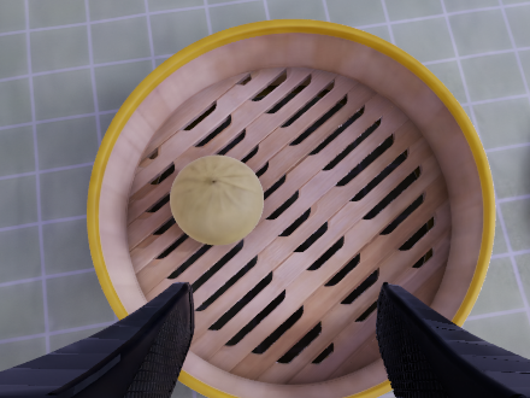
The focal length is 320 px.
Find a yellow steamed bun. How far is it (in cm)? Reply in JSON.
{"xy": [201, 211], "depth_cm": 17.2}
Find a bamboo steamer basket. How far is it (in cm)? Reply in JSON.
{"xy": [125, 181], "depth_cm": 20.3}
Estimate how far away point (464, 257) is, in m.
0.19
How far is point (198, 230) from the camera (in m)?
0.18
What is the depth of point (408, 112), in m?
0.22
